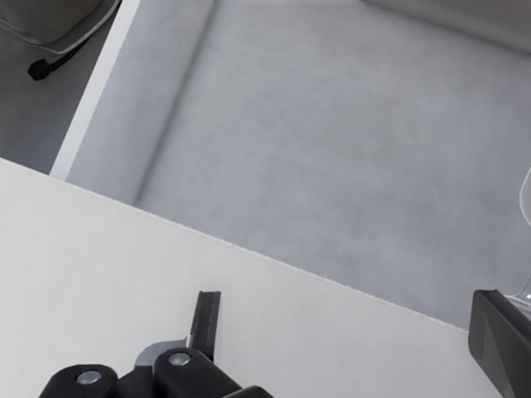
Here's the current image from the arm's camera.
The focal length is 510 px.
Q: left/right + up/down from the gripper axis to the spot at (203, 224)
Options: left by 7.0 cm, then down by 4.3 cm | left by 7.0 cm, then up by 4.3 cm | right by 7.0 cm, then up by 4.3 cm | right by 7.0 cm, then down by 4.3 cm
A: left by 7.0 cm, then down by 4.3 cm
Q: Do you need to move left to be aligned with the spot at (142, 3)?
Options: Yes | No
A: Yes
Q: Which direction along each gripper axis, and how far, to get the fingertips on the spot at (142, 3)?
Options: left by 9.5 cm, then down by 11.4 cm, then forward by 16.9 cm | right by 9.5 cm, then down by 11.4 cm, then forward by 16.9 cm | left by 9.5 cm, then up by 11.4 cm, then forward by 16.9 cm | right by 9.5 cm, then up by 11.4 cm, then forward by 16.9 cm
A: left by 9.5 cm, then up by 11.4 cm, then forward by 16.9 cm
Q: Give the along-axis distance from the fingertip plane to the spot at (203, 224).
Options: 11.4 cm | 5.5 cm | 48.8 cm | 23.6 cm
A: 23.6 cm
